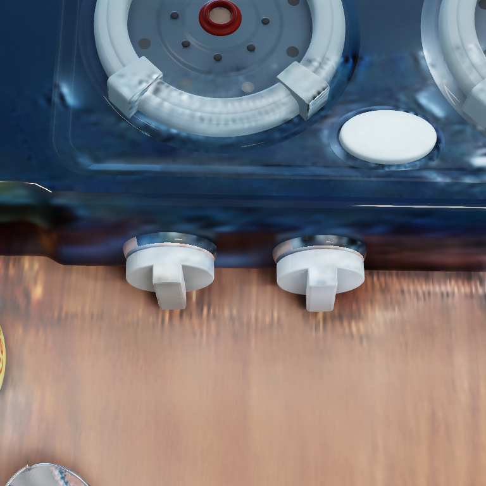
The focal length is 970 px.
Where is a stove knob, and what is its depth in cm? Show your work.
Pixel: (170, 281)
Opposite edges: (126, 277), (213, 277)
Size in the image = 213 - 126 = 87 px
True size: about 2.7 cm
Distance = focal length * true size / size in the image = 970 * 2.7 / 87 = 30.1 cm
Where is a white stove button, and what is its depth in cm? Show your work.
Pixel: (412, 138)
Opposite edges: (339, 137), (436, 137)
Size in the image = 436 - 339 = 97 px
True size: about 3.0 cm
Distance = focal length * true size / size in the image = 970 * 3.0 / 97 = 30.0 cm
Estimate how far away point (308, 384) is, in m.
0.313
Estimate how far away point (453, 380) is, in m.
0.315
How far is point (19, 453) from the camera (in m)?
0.301
